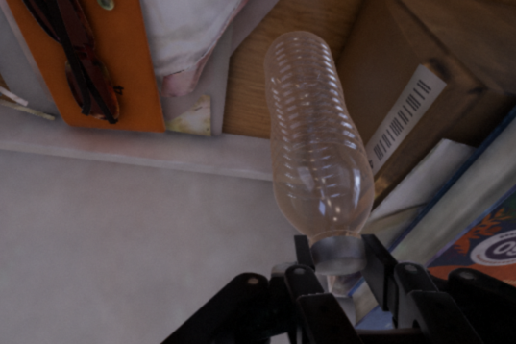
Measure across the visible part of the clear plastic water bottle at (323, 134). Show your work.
True size ≈ 5.6 cm
Edges: (271, 144), (357, 129)
Size in the image = sqrt((357 - 271)^2 + (144 - 129)^2) = 87 px
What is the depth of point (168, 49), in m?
0.267
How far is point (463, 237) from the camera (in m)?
0.152
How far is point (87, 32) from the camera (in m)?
0.242
